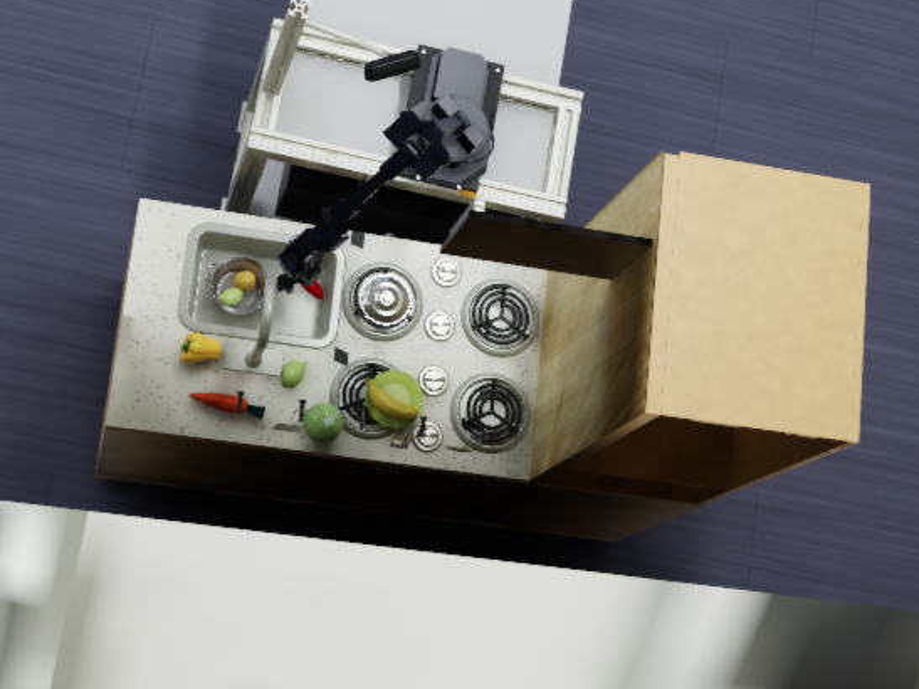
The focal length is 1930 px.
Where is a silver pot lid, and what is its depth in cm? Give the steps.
Pixel: (383, 293)
Endpoints: (363, 311), (408, 288)
Size in the image = √((408 − 363)² + (311 − 288)²) = 51 px
True size ≈ 8.7 cm
Distance = focal length × true size ÷ size in the image = 1930 × 8.7 ÷ 51 = 329.2 cm
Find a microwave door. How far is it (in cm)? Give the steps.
Pixel: (587, 249)
Endpoints: (453, 225), (643, 255)
Size in the image = √((643 − 453)² + (255 − 225)²) = 192 px
True size ≈ 27.8 cm
Distance = focal length × true size ÷ size in the image = 1930 × 27.8 ÷ 192 = 279.4 cm
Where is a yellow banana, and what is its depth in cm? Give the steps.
Pixel: (390, 407)
Endpoints: (368, 390), (411, 418)
Size in the image = √((411 − 368)² + (418 − 390)²) = 51 px
True size ≈ 8.5 cm
Distance = focal length × true size ÷ size in the image = 1930 × 8.5 ÷ 51 = 321.7 cm
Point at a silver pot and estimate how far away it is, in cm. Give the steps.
Pixel: (256, 294)
Endpoints: (226, 258), (252, 310)
Size in the image = √((252 − 226)² + (310 − 258)²) = 58 px
True size ≈ 9.9 cm
Distance = focal length × true size ÷ size in the image = 1930 × 9.9 ÷ 58 = 329.4 cm
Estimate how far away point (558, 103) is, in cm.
345.5
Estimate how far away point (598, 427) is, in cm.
289.1
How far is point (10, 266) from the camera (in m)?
3.716
